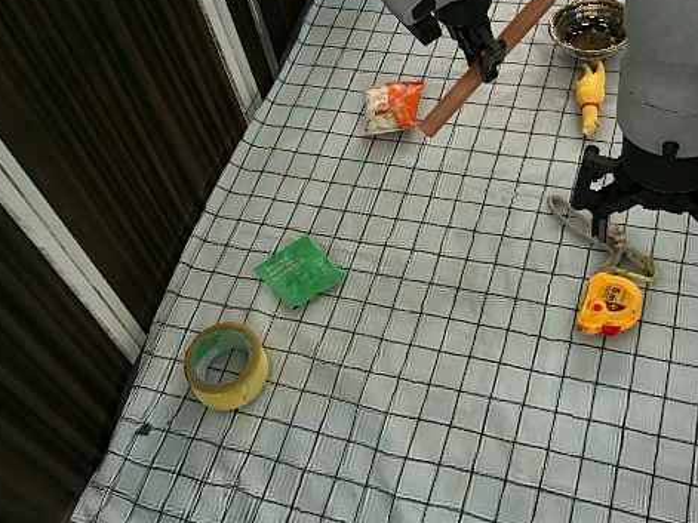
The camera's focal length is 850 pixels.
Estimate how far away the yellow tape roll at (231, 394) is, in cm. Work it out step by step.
Physical size ≈ 10.9 cm
Opposite edges: (207, 328), (245, 404)
Size in the image = √((245 - 207)² + (404 - 328)²) = 85 px
Distance = focal length · physical size / size in the image = 850 · 10.9 / 85 = 109.0 cm
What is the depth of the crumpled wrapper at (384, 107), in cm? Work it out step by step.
Physical size ≈ 8.0 cm
Opposite edges: (366, 108), (417, 106)
Size in the image = √((417 - 366)² + (108 - 106)²) = 51 px
Distance = focal length · physical size / size in the image = 850 · 8.0 / 51 = 133.3 cm
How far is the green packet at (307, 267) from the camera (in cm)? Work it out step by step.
Physical size ≈ 8.6 cm
Opposite edges: (274, 290), (325, 255)
Size in the image = √((325 - 274)² + (290 - 255)²) = 62 px
Distance = focal length · physical size / size in the image = 850 · 8.6 / 62 = 117.9 cm
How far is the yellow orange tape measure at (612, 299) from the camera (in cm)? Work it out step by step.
Physical size ≈ 7.5 cm
Opposite edges: (603, 334), (619, 277)
Size in the image = √((619 - 603)² + (334 - 277)²) = 59 px
Distance = focal length · physical size / size in the image = 850 · 7.5 / 59 = 108.1 cm
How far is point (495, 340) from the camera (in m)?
1.06
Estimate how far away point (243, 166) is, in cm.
132.7
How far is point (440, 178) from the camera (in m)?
1.24
